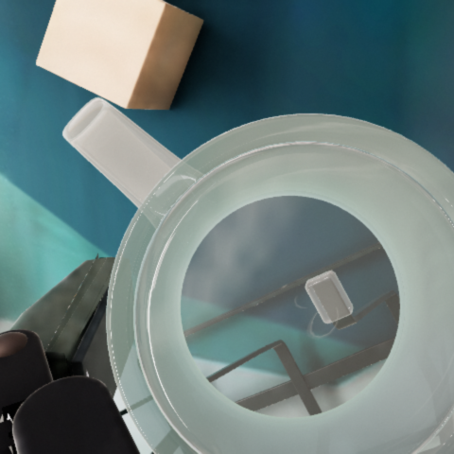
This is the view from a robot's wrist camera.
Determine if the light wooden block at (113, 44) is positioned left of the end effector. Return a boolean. True
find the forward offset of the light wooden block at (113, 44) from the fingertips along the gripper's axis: 8.7 inches.
